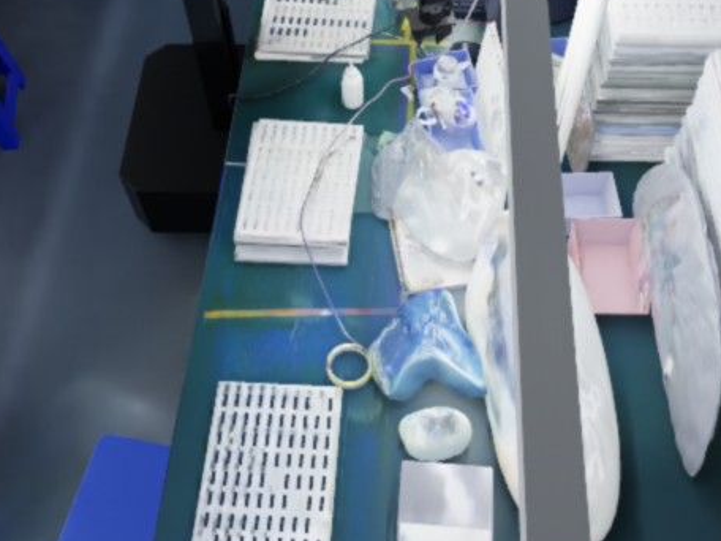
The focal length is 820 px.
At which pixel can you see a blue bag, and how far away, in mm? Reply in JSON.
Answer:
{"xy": [413, 351], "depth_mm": 1464}

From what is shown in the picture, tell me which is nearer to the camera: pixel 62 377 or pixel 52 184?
pixel 62 377

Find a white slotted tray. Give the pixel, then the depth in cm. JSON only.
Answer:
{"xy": [249, 522], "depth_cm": 136.5}

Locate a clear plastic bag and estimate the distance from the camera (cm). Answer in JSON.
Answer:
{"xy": [440, 185], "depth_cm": 163.8}

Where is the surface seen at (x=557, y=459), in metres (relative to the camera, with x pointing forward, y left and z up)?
(0.755, -0.181, -0.174)

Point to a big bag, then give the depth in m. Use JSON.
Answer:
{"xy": [696, 416], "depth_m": 1.319}

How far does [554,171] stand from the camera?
0.94 m

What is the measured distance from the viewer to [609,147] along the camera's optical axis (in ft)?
5.74

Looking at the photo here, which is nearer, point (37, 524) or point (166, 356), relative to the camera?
point (37, 524)

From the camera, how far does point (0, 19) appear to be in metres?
3.14

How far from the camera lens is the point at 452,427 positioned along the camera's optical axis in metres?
1.39

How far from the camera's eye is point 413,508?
130.8 cm

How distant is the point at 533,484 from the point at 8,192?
7.848 ft

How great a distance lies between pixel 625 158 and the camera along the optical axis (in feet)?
5.80

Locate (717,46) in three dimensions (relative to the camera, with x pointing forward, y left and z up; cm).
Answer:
(150.8, -65.3, 41.0)

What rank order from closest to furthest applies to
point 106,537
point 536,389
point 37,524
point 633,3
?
1. point 536,389
2. point 633,3
3. point 106,537
4. point 37,524

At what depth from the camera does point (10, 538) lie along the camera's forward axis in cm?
210.4

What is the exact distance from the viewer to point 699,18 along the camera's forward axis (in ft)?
4.94

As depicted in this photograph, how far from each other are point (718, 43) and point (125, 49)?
2.20m

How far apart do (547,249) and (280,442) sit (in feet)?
2.39

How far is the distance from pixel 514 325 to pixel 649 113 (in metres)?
0.97
